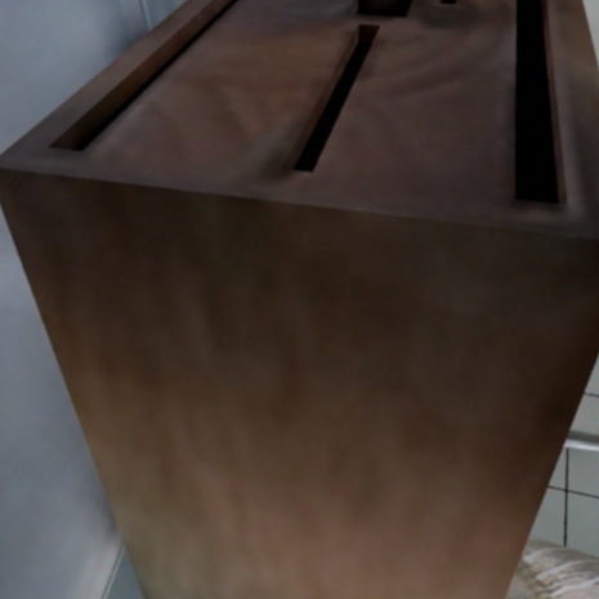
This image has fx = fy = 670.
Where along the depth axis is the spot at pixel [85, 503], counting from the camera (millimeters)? 136 millimeters from the camera.
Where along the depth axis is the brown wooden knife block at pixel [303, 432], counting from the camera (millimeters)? 95 millimeters from the camera.
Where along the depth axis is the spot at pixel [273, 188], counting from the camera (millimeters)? 72 millimeters from the camera.
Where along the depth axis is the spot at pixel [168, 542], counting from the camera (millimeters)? 128 millimeters from the camera.
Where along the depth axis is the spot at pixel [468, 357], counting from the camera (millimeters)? 78 millimeters from the camera.
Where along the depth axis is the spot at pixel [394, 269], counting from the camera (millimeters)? 72 millimeters from the camera.
